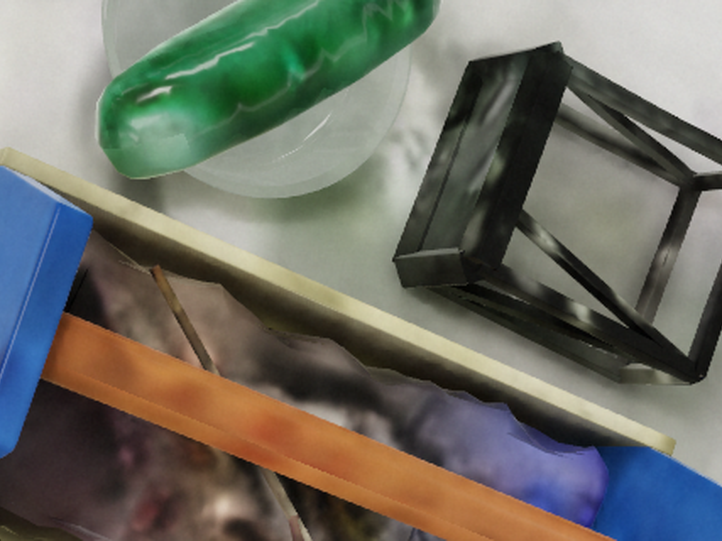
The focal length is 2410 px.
### Is point (697, 411) less than 0.4 m from the camera?
[a] No
[b] Yes
[a]

### Q: distance between point (413, 49) and point (115, 382)?
[a] 0.354 m
[b] 0.229 m
[b]

### Depth reading at point (587, 337)?
[a] 0.816 m
[b] 1.200 m
[a]

